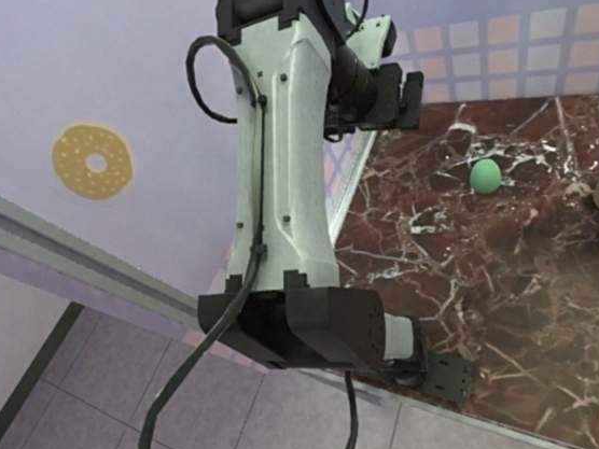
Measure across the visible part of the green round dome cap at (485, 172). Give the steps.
True size ≈ 6.6 cm
Endpoints: (485, 159), (485, 192)
Apparent size = 192 - 159 = 33 px
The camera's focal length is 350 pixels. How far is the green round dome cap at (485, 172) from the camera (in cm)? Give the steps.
Distance = focal length × true size / apparent size = 350 × 6.6 / 33 = 70.0 cm
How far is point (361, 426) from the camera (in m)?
1.304
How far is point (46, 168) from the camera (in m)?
0.384
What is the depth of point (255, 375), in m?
1.548
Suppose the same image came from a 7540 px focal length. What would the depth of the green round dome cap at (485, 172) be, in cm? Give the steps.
Distance = focal length × true size / apparent size = 7540 × 6.6 / 33 = 1508.0 cm
